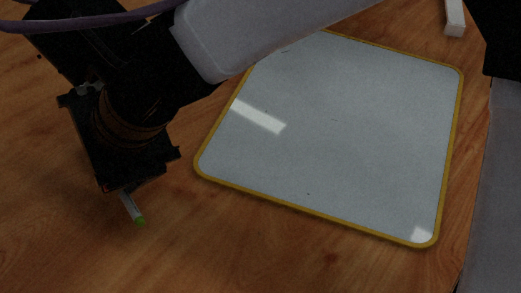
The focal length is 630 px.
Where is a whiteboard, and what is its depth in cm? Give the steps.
Position in the image: (381, 130)
Opposite edges: (233, 92), (450, 163)
Size in pixels = √((450 - 233)² + (163 - 92)²) = 228 px
True size ≈ 28.1 cm
Depth = focal length × true size / size in pixels = 630 × 28.1 / 228 = 77.6 cm
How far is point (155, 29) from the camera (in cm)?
38.5
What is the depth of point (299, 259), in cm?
63.0
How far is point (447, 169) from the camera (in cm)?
73.9
